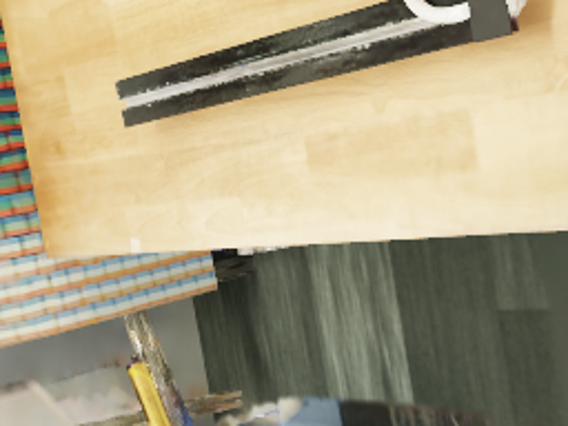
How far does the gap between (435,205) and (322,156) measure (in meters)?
0.187

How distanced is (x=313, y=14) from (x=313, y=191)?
0.226 m

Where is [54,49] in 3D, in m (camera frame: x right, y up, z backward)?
(-0.365, 0.259, -1.881)

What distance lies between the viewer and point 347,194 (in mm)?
1482

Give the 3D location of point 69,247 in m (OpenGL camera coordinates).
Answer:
(-0.354, -0.057, -1.946)

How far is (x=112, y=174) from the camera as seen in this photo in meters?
1.828

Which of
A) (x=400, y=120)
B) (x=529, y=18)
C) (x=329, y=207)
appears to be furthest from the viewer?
(x=329, y=207)

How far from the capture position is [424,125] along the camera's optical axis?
1.375m

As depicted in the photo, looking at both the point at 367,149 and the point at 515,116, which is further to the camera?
the point at 367,149

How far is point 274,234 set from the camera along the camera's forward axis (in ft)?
5.217

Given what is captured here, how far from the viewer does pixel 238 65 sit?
150.0 cm

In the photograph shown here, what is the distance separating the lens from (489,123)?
1.310m

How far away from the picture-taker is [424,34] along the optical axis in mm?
1284

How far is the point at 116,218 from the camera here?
1840 millimetres

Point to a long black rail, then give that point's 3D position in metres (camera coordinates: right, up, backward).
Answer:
(489, 12), at (0.213, 0.208, -1.220)

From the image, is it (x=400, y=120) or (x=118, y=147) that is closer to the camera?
(x=400, y=120)

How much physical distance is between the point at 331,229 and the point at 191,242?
286 mm

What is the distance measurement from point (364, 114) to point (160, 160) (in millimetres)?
412
